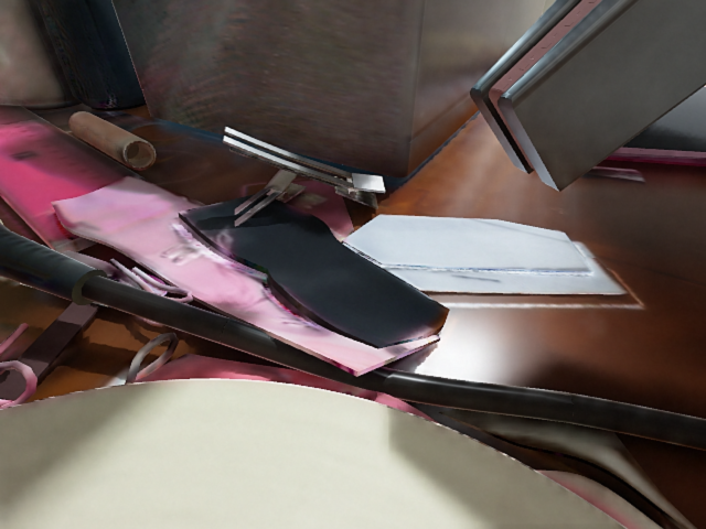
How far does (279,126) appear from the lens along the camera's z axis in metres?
0.170

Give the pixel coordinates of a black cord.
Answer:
(402, 389)

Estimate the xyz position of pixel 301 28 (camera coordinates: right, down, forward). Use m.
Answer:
(-0.020, -0.094, 0.138)

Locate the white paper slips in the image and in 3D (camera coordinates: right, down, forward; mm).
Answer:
[407,257], at (17, -2, 110)

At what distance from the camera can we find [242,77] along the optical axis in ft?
0.538

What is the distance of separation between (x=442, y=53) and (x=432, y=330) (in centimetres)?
12.5

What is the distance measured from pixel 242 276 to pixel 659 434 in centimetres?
9.8

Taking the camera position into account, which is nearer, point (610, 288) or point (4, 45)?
point (610, 288)

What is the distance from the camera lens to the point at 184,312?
7.5cm

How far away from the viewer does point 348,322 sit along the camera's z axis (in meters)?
0.079

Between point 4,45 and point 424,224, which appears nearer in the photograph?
point 424,224

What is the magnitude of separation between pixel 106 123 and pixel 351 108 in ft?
0.389

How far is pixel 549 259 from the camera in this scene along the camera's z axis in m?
0.112

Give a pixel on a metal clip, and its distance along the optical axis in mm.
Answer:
(354, 191), 126 mm

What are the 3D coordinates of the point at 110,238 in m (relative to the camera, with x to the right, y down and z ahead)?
(-0.071, -0.008, 0.102)

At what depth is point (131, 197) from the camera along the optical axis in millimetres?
123

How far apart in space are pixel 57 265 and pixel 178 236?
3.3 centimetres

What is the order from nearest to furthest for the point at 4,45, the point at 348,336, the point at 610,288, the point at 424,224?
the point at 348,336
the point at 610,288
the point at 424,224
the point at 4,45

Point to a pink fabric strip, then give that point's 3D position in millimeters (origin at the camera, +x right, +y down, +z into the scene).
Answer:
[111, 217], at (-77, -15, 112)

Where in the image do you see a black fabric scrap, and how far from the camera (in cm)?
(305, 267), 10.0 cm

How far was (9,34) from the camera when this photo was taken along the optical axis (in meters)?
0.195

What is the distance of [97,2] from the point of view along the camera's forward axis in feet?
0.634
